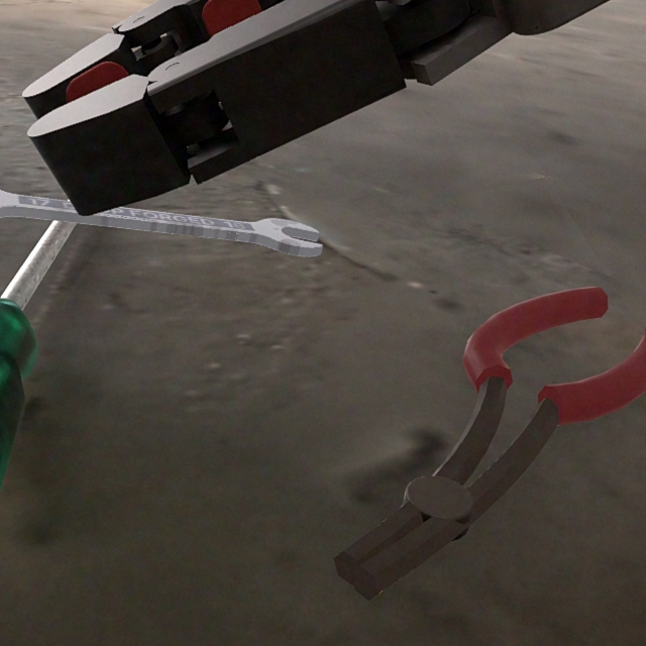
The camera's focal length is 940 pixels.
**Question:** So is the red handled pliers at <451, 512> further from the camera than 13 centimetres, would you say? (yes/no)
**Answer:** yes

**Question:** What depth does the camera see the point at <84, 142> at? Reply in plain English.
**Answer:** The camera is separated from the point at <84, 142> by 35.9 centimetres.

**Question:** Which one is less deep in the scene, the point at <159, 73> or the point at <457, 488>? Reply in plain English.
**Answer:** Between the point at <457, 488> and the point at <159, 73>, the nearer to the camera turns out to be the point at <457, 488>.

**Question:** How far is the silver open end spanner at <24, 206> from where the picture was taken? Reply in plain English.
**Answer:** The distance between the lens and the silver open end spanner at <24, 206> is 40.7 centimetres.

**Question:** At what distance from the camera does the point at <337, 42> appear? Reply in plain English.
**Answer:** The distance between the lens and the point at <337, 42> is 34.3 centimetres.

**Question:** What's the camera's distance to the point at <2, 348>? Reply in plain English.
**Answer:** The camera sees the point at <2, 348> at a depth of 28.9 centimetres.

